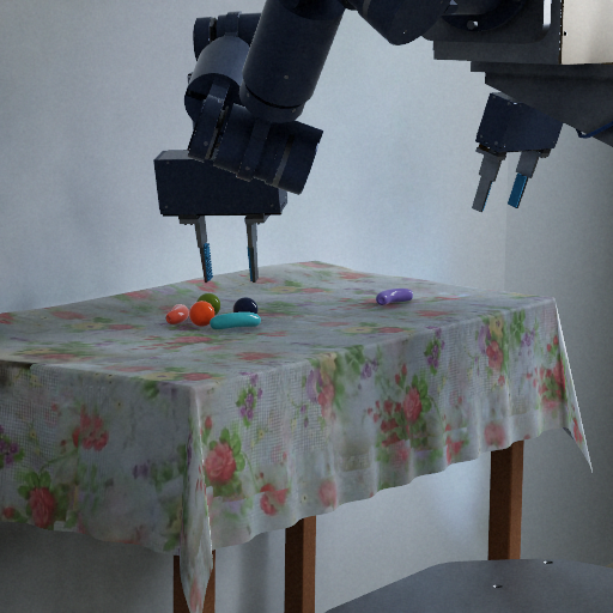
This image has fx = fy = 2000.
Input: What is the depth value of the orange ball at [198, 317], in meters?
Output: Approximately 2.55 m
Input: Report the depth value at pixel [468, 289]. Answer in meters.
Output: Approximately 2.90 m
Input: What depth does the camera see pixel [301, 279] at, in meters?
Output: Approximately 2.94 m
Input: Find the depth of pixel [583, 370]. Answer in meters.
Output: Approximately 3.96 m
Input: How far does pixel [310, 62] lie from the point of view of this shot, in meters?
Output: Approximately 2.12 m
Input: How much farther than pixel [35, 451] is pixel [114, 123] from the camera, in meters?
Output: Approximately 0.41 m
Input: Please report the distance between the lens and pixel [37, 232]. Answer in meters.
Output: Approximately 2.62 m
